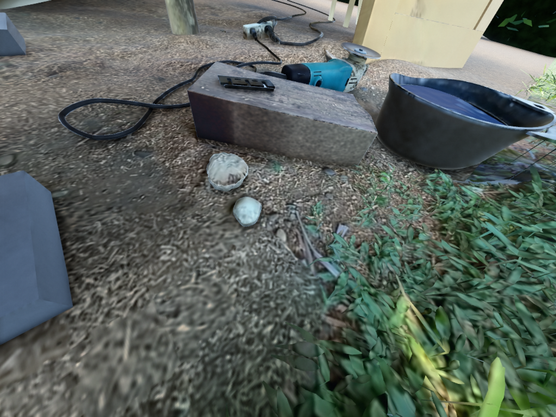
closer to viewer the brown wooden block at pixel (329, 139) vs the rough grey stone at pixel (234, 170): The rough grey stone.
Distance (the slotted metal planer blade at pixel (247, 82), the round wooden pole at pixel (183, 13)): 52 cm.
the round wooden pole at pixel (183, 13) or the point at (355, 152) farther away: The round wooden pole at pixel (183, 13).
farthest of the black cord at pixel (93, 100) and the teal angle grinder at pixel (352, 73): The teal angle grinder.
